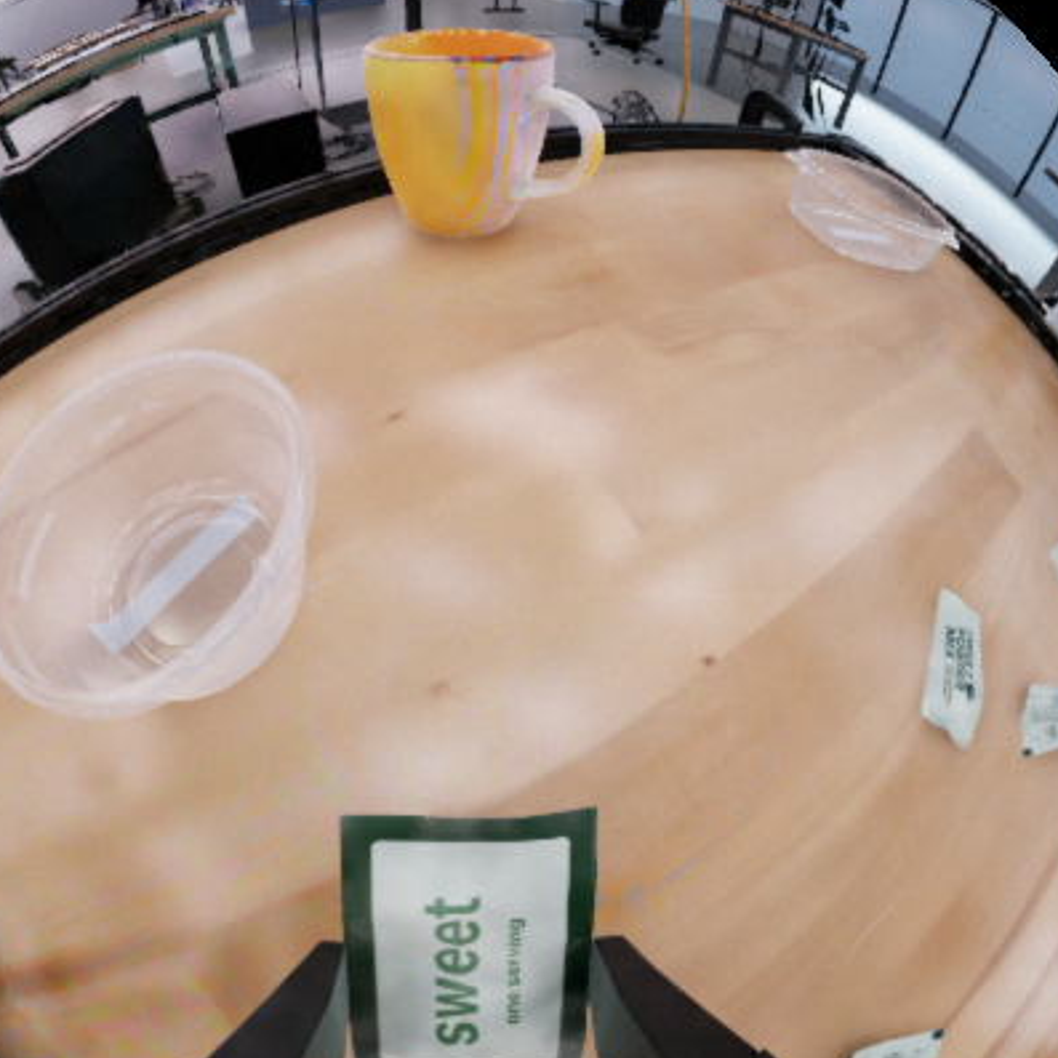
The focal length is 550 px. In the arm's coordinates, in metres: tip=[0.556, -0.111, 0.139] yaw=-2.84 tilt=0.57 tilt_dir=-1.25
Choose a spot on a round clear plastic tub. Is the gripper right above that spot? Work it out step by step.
Round clear plastic tub: at (131, 521)
Going straight down, the gripper lands at: (464, 897)
Error right in the image ≈ -0.120 m
Error up in the image ≈ 0.117 m
Image right, in the arm's axes = (cos(yaw), sin(yaw)) = (cos(-2.84), sin(-2.84)) = (-0.955, -0.297)
Image up, in the arm's axes = (-sin(yaw), cos(yaw)) = (0.297, -0.955)
Move = error right × image right + error up × image up = -0.120 × (-0.955, -0.297) + 0.117 × (0.297, -0.955) = (0.149, -0.076) m
Target = tip + move = (0.556, -0.111) + (0.149, -0.076) = (0.705, -0.187) m
Length of the move = √(0.149² + (-0.076)²) = 0.167 m
Lined up (within 0.02 m)? 0.167 ≥ 0.02, so no
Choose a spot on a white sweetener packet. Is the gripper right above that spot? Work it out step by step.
White sweetener packet: at (947, 688)
Going straight down, the gripper lands at: (464, 897)
Error right in the image ≈ 0.187 m
Error up in the image ≈ 0.048 m
Image right, in the arm's axes = (cos(yaw), sin(yaw)) = (cos(-2.84), sin(-2.84)) = (-0.955, -0.297)
Image up, in the arm's axes = (-sin(yaw), cos(yaw)) = (0.297, -0.955)
Move = error right × image right + error up × image up = 0.187 × (-0.955, -0.297) + 0.048 × (0.297, -0.955) = (-0.164, -0.101) m
Target = tip + move = (0.556, -0.111) + (-0.164, -0.101) = (0.392, -0.212) m
Length of the move = √((-0.164)² + (-0.101)²) = 0.193 m
Lined up (within 0.02 m)? 0.193 ≥ 0.02, so no
